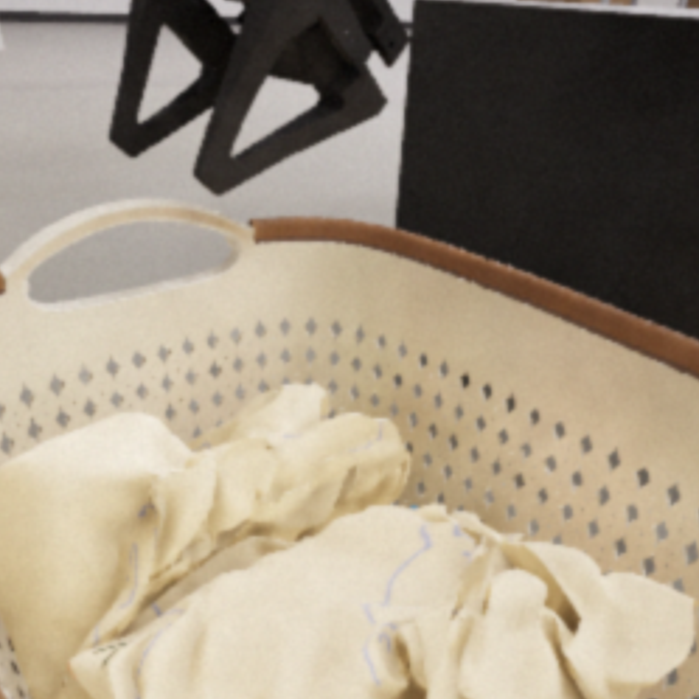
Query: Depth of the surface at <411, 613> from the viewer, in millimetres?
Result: The camera is separated from the surface at <411, 613> by 210 mm.
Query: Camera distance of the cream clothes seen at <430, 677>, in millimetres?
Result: From the viewpoint of this photo, the cream clothes seen at <430, 677> is 185 mm away.
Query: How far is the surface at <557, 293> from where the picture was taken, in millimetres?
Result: Looking through the camera, the surface at <557, 293> is about 280 mm away.
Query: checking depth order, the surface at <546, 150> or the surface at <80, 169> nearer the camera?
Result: The nearer to the camera, of the surface at <546, 150> and the surface at <80, 169>, is the surface at <546, 150>.
